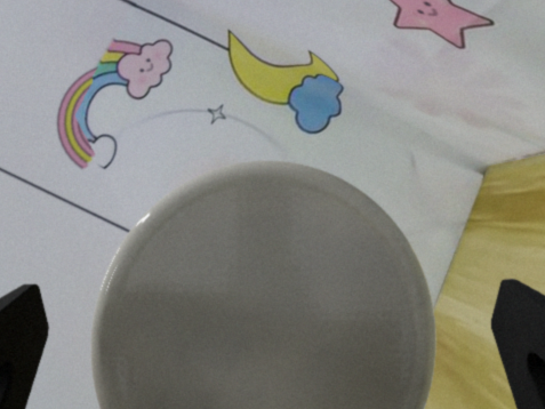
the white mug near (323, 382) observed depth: 12.4 cm
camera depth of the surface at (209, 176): 12.4 cm
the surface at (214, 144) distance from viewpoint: 66.8 cm
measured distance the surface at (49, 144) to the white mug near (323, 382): 65.4 cm
